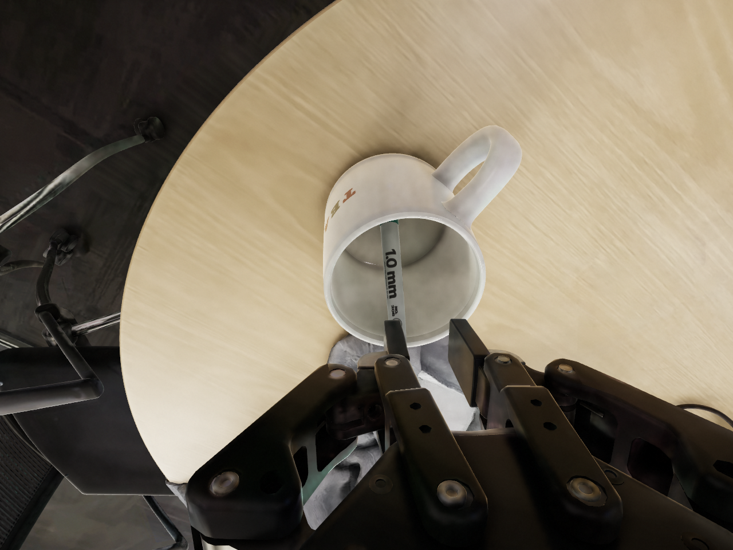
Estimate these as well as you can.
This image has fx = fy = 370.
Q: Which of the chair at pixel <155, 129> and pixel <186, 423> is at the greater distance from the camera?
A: The chair at pixel <155, 129>.
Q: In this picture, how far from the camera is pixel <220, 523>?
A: 7.2 cm.
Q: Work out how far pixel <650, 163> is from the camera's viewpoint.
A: 27.3 cm.
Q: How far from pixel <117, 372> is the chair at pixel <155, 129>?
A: 59.1 cm.
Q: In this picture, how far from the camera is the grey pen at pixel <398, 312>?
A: 21.6 cm.
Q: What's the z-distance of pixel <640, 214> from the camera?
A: 29.3 cm.
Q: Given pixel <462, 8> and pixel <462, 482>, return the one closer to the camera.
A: Pixel <462, 482>.
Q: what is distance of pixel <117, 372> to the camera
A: 69.8 cm.
